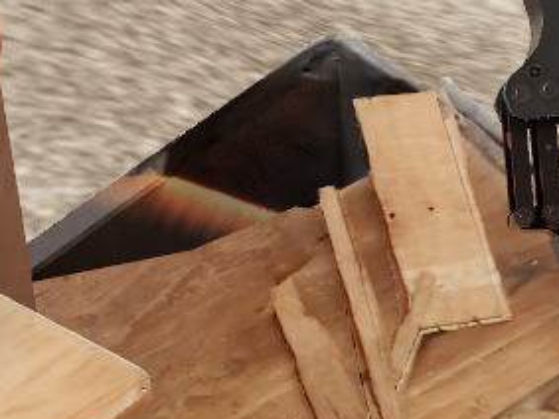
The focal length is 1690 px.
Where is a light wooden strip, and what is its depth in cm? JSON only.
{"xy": [453, 261], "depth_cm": 76.2}
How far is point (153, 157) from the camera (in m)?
0.820
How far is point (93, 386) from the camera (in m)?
0.436
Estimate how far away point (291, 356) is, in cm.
72.8
